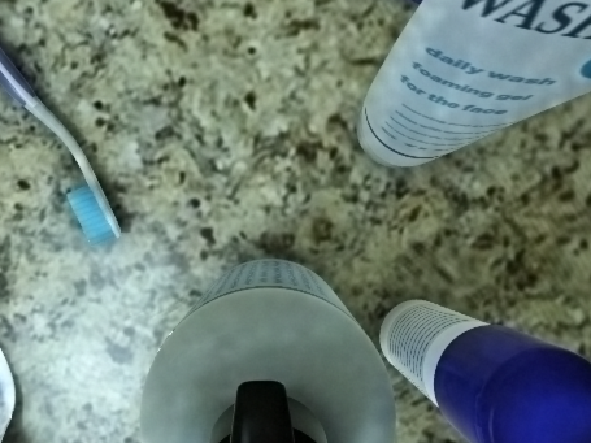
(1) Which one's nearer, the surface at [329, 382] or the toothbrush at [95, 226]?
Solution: Should be the surface at [329, 382].
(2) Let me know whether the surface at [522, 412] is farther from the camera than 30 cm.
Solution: no
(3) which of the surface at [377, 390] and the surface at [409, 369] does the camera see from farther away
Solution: The surface at [409, 369] is the farther one.
